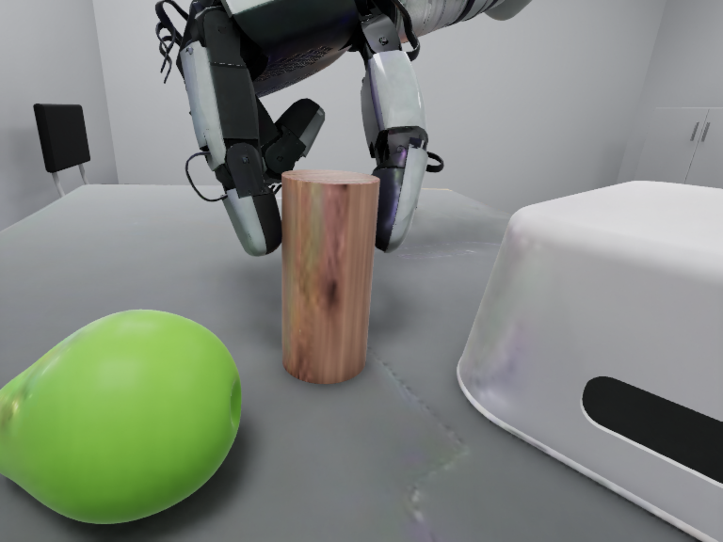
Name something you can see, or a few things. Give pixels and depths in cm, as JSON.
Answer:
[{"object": "white plastic bin", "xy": [638, 294], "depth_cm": 14.1}, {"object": "wooden cylinder", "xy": [336, 236], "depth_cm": 17.9}, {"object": "green pear", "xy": [146, 447], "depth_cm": 10.7}]

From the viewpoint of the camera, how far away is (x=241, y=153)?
180 millimetres

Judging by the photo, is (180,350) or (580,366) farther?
(580,366)

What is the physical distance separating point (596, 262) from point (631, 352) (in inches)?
1.31

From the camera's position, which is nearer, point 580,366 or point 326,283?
point 580,366

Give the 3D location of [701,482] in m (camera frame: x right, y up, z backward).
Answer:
(0.111, -0.069, -0.135)

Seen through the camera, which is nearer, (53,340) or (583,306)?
(583,306)

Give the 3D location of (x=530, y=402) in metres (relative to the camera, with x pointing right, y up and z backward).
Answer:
(0.070, -0.054, -0.172)

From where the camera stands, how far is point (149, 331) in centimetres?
12.1

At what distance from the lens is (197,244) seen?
1.308 feet

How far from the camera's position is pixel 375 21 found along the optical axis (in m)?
0.212

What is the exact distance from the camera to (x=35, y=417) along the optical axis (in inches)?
4.23

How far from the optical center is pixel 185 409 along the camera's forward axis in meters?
0.114

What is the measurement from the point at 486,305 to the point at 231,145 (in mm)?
135

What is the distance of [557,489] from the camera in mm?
154

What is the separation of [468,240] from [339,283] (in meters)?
0.317

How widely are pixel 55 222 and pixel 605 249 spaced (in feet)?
1.652

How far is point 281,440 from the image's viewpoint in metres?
0.168
